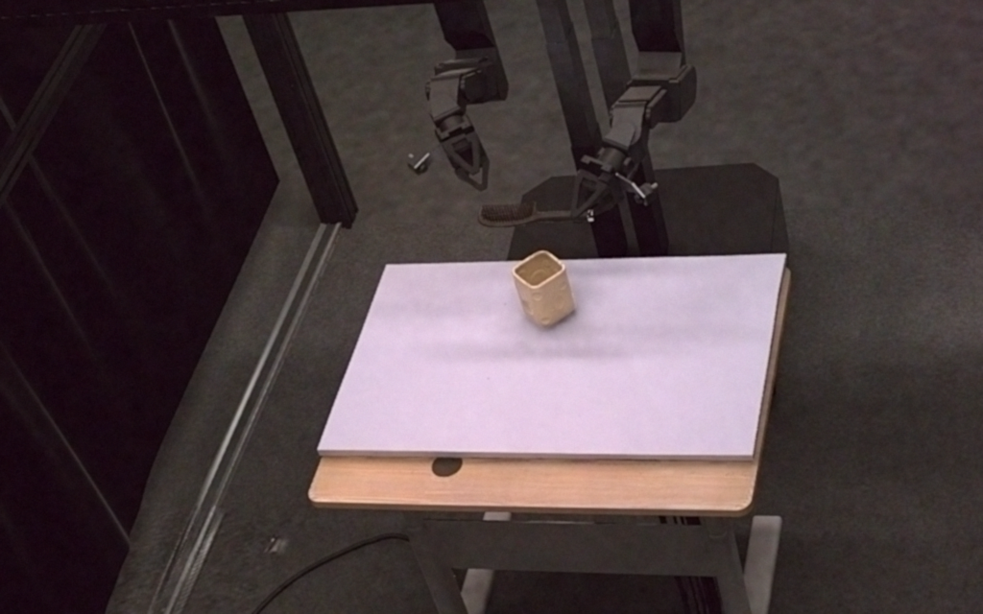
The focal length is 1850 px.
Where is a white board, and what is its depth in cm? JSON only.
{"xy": [639, 350], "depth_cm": 335.8}
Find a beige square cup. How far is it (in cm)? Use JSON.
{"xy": [539, 279], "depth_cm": 348.6}
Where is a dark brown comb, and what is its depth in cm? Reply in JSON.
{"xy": [518, 221], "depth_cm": 331.1}
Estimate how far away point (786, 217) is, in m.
4.494
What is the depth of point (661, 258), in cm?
352.3
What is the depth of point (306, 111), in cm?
460.2
